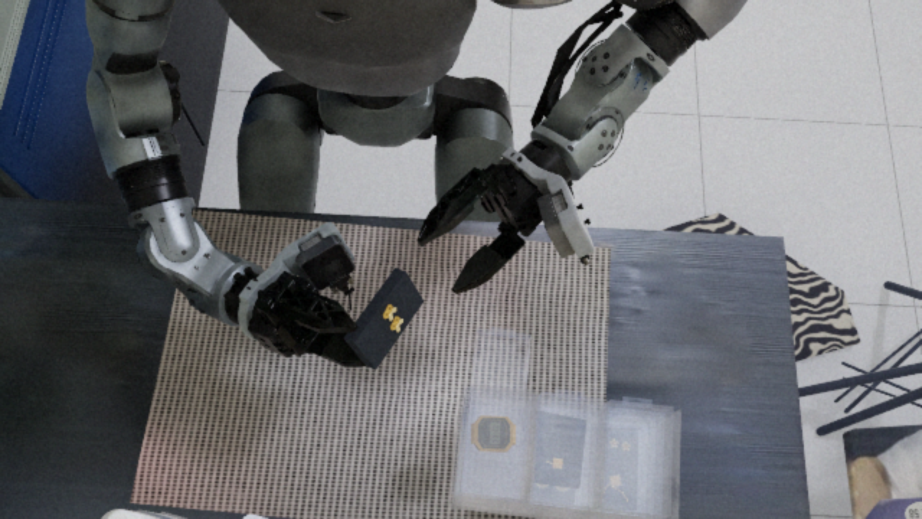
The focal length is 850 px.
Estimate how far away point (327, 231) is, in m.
0.751
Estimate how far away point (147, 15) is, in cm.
66.2
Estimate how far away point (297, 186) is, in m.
1.009
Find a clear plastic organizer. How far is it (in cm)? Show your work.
Pixel: (549, 466)
Opposite edges: (458, 416), (679, 442)
Size in the image = sqrt((679 - 458)**2 + (442 - 416)**2) = 223 px
Physical size ~ 18.5 cm
Depth = focal length * physical size / size in the image = 850 * 18.5 / 223 = 70.5 cm
